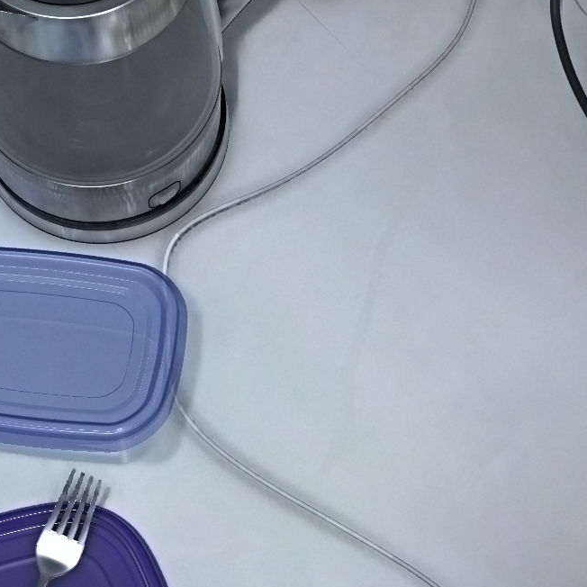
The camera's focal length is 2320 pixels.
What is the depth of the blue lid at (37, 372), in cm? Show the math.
Real span ~ 11.7 cm
Endpoints: (28, 446), (52, 251)
Span in pixels = sqrt((52 - 28)**2 + (446 - 251)**2) = 196 px
Distance = focal length * real span / span in pixels = 2320 * 11.7 / 196 = 138.5 cm
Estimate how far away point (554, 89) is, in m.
1.466
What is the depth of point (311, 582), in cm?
132.7
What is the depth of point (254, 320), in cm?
140.4
